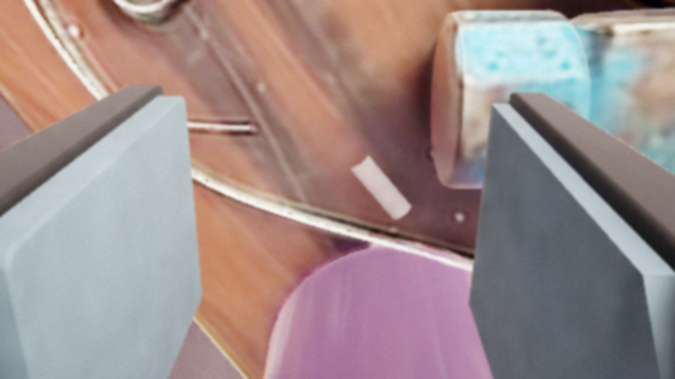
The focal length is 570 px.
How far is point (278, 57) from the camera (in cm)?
15.0
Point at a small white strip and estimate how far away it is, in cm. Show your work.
Pixel: (375, 185)
Edge pixels: (360, 163), (404, 214)
Span in the image = sqrt((404 - 360)**2 + (214 - 163)**2) = 67 px
Physical span ~ 2.0 cm
Distance = focal length * physical span / span in the image = 570 * 2.0 / 67 = 17.0 cm
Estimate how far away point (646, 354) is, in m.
0.03
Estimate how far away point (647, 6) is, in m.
0.14
